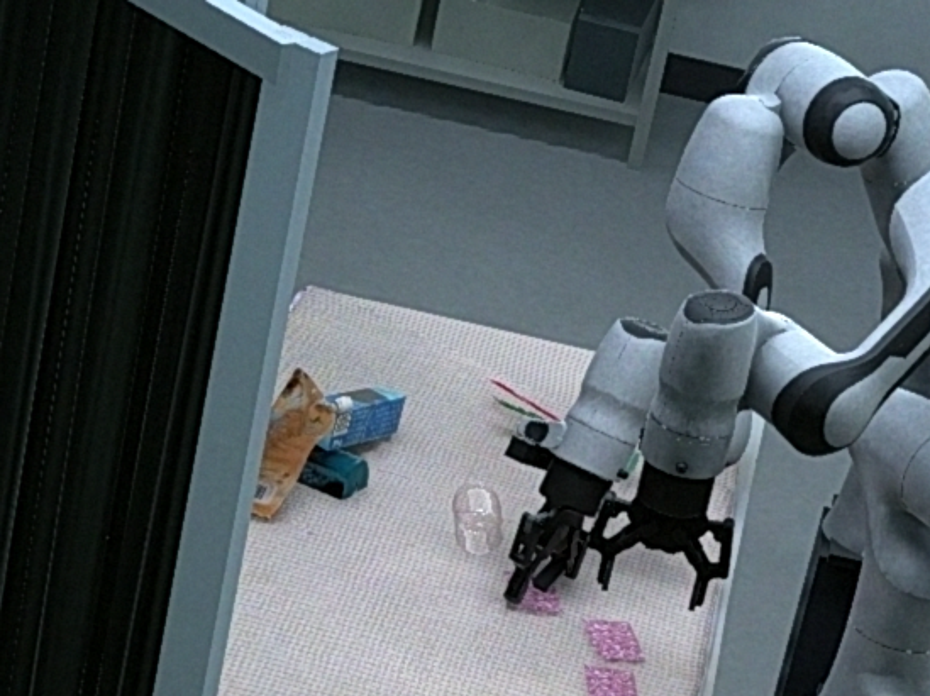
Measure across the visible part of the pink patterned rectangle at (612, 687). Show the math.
True size ≈ 5.7 cm
Edge pixels: (586, 684), (636, 691)
Apparent size = sqrt((636 - 586)^2 + (691 - 684)^2) = 50 px
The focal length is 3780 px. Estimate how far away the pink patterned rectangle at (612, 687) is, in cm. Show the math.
Distance from the camera = focal length * true size / apparent size = 3780 * 5.7 / 50 = 430.9 cm
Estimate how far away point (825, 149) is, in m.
4.208
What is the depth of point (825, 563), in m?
4.576
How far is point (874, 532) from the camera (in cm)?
405.5
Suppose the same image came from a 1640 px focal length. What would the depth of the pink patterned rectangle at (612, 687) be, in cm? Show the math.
Distance from the camera = focal length * true size / apparent size = 1640 * 5.7 / 50 = 187.0 cm
